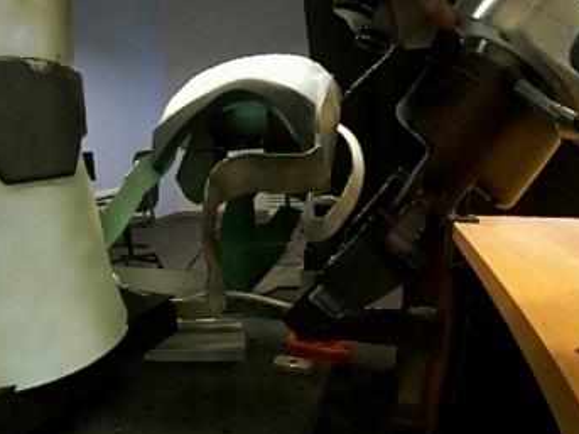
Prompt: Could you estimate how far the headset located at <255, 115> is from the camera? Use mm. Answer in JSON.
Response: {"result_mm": 333}

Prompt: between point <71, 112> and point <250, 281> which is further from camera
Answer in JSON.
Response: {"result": "point <250, 281>"}

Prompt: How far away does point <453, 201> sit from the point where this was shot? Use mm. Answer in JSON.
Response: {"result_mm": 156}

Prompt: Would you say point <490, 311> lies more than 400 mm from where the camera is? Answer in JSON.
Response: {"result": true}

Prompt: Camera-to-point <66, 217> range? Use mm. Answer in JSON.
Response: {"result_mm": 158}

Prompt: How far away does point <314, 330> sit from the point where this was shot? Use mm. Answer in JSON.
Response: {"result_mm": 222}

